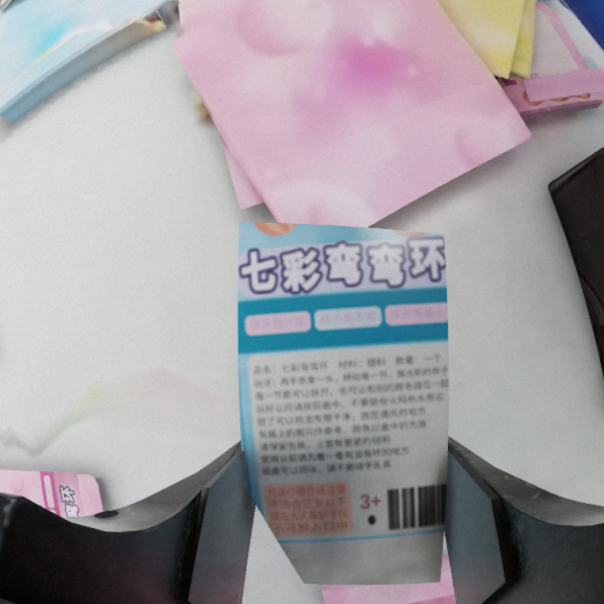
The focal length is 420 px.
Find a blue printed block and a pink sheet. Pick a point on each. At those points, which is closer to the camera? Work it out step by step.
Blue printed block: at (372, 373), depth: about 12.7 cm
Pink sheet: at (396, 81), depth: about 19.4 cm
Comparison: 12.7 < 19.4
Answer: blue printed block
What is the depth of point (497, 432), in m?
0.23
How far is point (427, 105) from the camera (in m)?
0.20
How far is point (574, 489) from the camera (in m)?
0.23
